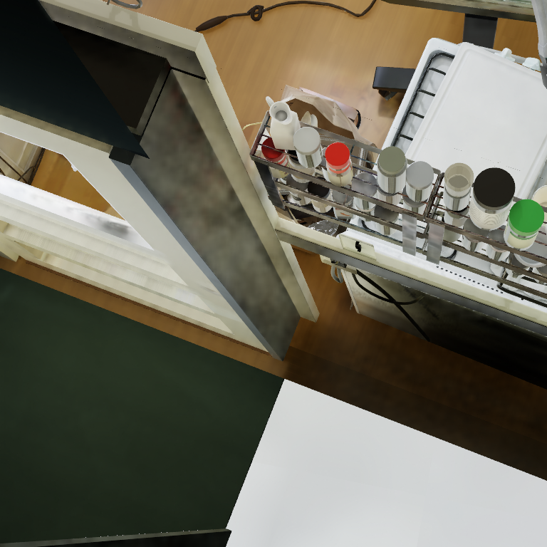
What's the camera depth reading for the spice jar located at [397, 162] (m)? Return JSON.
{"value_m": 1.86}

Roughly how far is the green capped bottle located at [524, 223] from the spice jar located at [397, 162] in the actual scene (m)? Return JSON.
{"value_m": 0.22}

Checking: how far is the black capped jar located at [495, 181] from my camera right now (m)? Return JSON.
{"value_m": 1.80}

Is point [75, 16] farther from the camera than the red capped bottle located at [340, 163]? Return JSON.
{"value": false}

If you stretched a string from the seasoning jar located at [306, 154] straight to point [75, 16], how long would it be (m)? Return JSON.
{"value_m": 0.48}

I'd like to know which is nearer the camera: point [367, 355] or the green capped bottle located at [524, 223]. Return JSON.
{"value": "green capped bottle located at [524, 223]"}

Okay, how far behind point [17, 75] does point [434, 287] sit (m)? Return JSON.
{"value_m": 0.96}

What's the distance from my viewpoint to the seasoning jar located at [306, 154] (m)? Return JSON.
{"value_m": 1.91}

